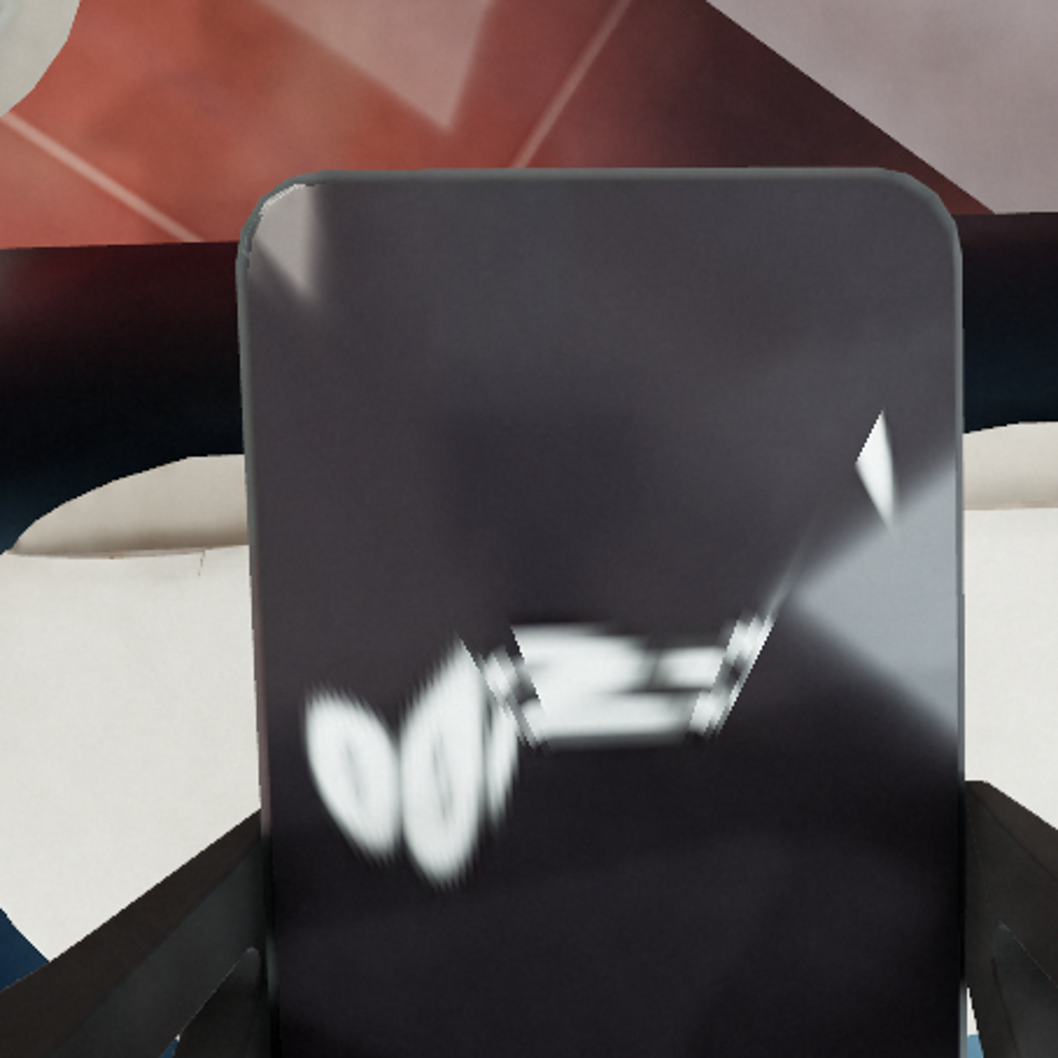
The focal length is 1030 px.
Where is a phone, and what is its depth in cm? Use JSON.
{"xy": [630, 786], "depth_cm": 10.3}
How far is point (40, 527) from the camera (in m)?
0.258
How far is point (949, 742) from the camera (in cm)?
10.5
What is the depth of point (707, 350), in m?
0.102
